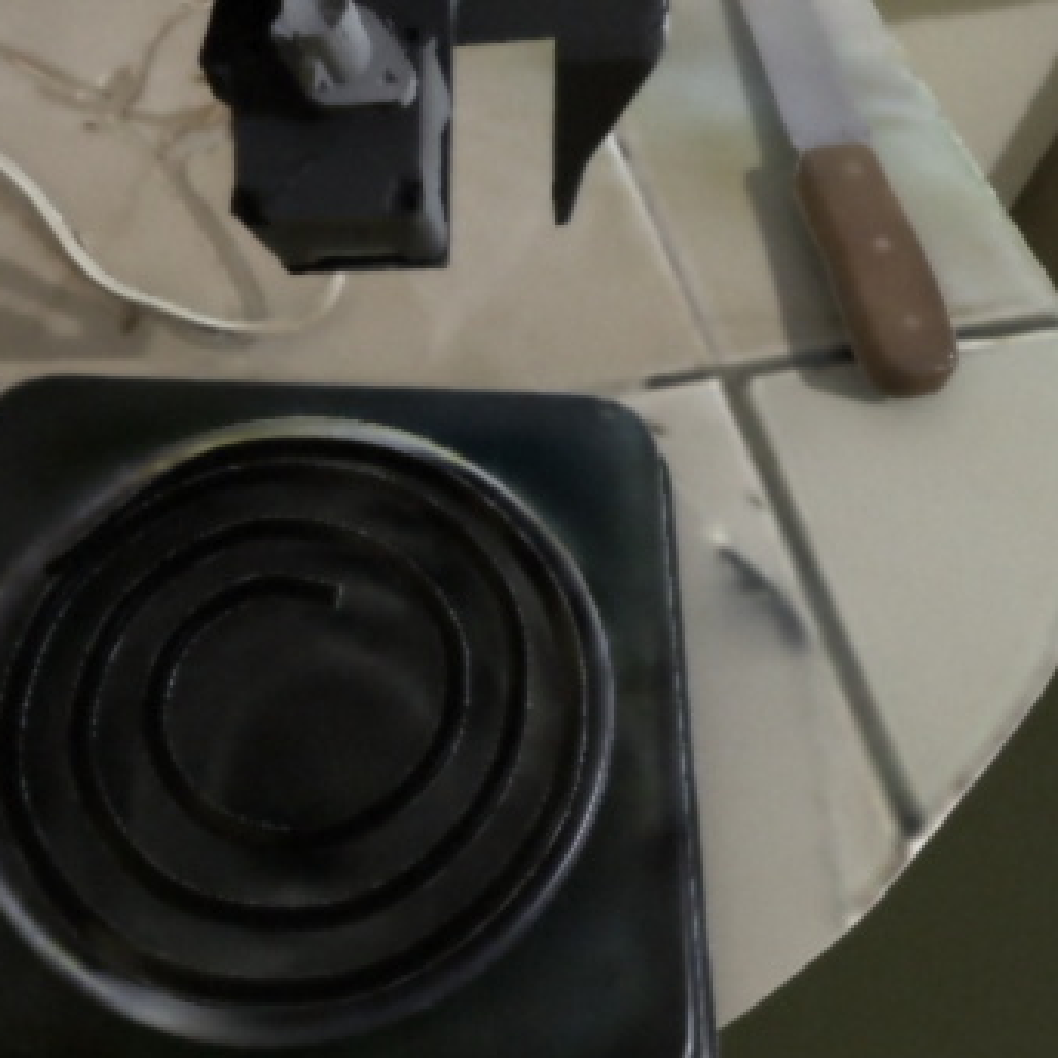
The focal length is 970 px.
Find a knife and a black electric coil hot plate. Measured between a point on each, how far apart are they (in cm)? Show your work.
Knife: pixel (883, 254), depth ≈ 35.5 cm
Black electric coil hot plate: pixel (279, 843), depth ≈ 22.1 cm
Difference in the image plane ≈ 26.9 cm
Depth difference = 35.5 - 22.1 = 13.4 cm
Distance = √(difference in the image plane² + depth difference²) = √(26.9² + 13.4²) = 30.1 cm
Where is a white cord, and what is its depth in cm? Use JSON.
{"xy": [41, 211], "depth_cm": 38.7}
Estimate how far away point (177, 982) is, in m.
0.207
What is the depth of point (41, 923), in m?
0.223
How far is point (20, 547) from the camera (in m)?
0.272
